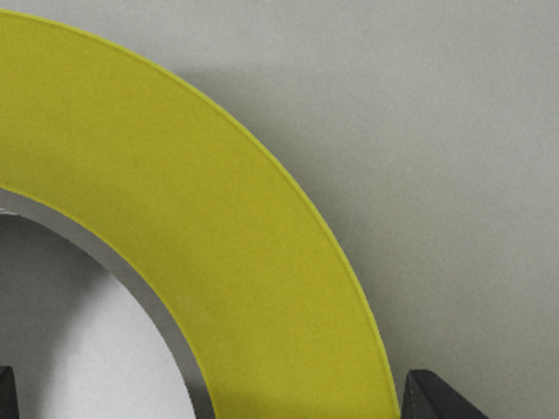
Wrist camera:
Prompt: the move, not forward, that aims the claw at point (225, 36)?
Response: right: 0.2 centimeters / up: 2.4 centimeters

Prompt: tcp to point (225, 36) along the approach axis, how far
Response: 7.3 centimeters

